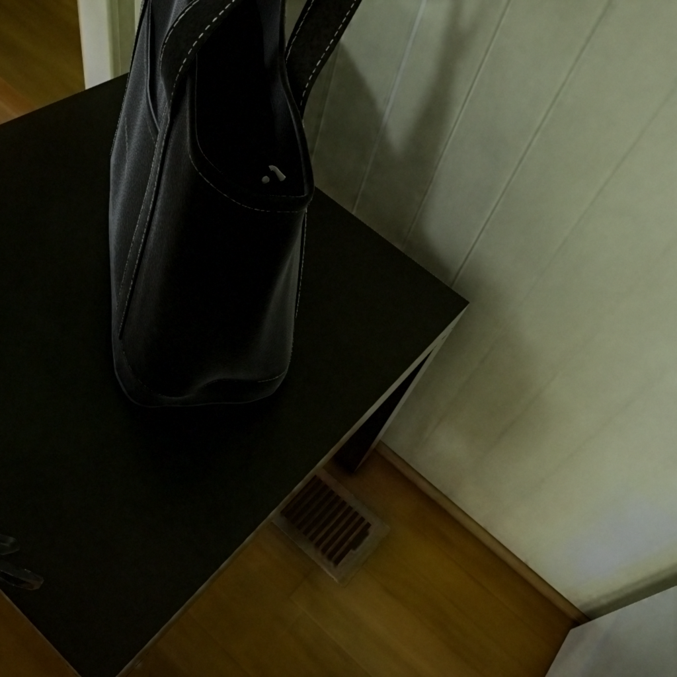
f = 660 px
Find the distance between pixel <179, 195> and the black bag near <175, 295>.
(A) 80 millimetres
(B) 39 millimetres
A
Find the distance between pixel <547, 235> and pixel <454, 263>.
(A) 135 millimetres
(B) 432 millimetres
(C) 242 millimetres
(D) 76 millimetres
A
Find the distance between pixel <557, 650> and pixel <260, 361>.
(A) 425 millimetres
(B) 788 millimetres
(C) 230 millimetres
B
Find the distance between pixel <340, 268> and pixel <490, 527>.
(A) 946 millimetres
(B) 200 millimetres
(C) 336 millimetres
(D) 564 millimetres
D
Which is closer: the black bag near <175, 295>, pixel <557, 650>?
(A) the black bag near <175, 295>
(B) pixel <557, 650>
A
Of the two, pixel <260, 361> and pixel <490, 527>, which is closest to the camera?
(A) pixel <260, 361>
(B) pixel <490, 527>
A
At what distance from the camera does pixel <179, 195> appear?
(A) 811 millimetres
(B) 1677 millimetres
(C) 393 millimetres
C
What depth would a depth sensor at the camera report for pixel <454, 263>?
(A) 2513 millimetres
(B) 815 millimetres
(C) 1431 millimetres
B
